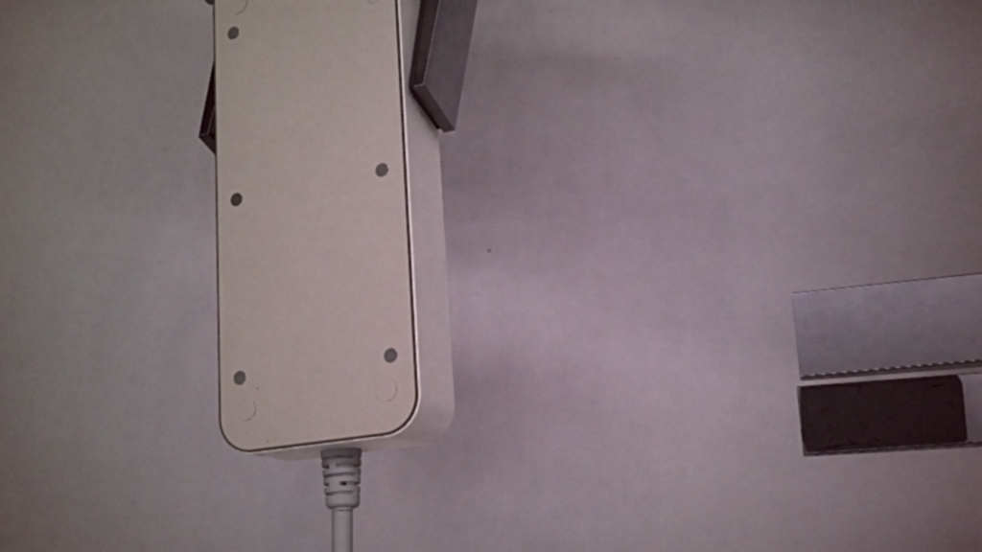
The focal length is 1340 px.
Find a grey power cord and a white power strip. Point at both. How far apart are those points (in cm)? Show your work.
Grey power cord: pixel (343, 539), depth: about 40.2 cm
White power strip: pixel (368, 178), depth: about 41.1 cm
Gap in the image plane: about 10.9 cm
Depth gap = 41.1 - 40.2 = 0.9 cm
Distance = sqrt(gap in the image plane^2 + depth gap^2) = sqrt(10.9^2 + 0.9^2) = 10.9 cm
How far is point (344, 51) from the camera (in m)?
0.424
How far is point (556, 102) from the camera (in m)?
0.636
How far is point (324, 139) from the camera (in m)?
0.420
